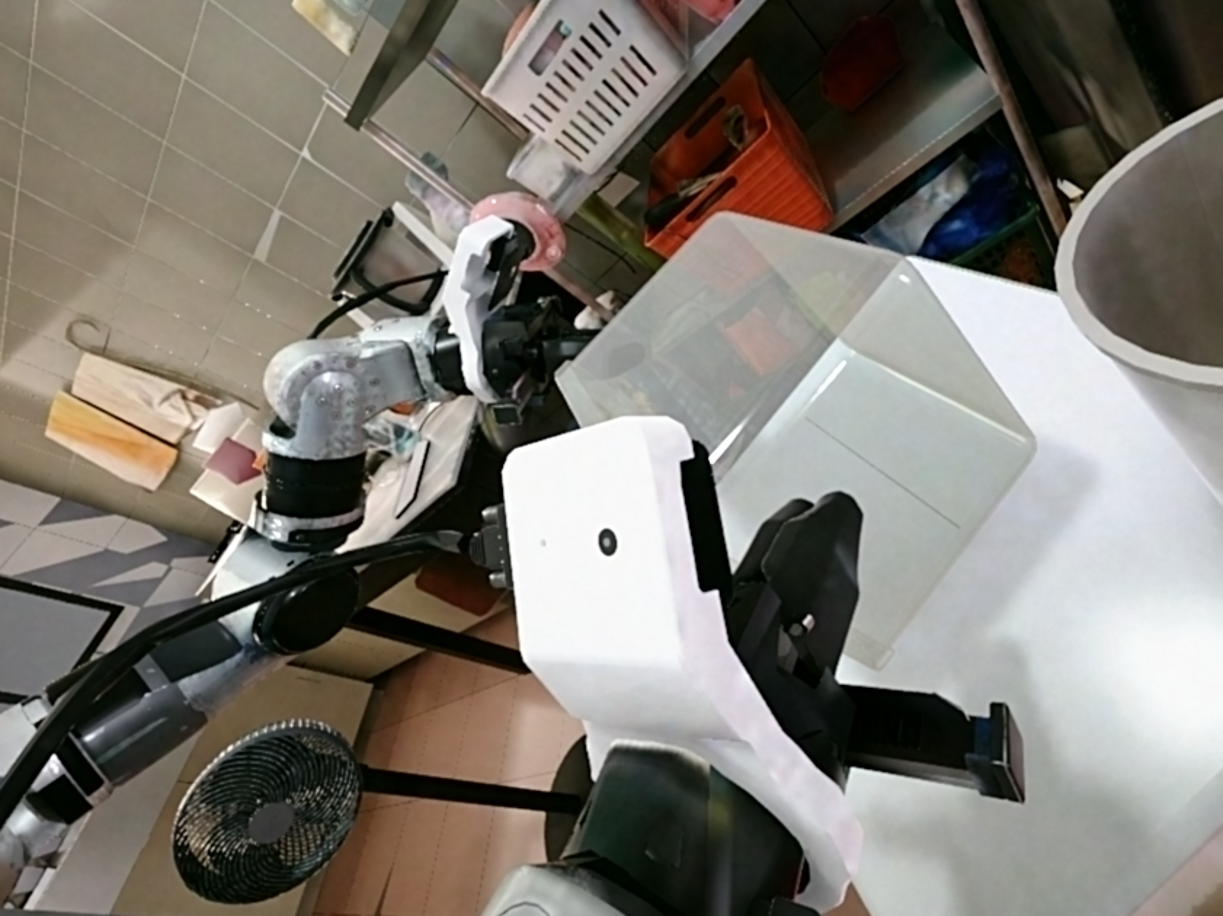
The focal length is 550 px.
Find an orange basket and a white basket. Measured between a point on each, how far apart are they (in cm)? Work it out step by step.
Orange basket: pixel (740, 173), depth ≈ 89.6 cm
White basket: pixel (642, 13), depth ≈ 72.0 cm
Gap across the image ≈ 20.6 cm
Depth gap = 89.6 − 72.0 = 17.6 cm
Total distance = √(gap across the image² + depth gap²) = √(20.6² + 17.6²) = 27.1 cm
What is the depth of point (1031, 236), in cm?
96.3
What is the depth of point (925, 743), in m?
0.125
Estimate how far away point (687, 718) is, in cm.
10.7
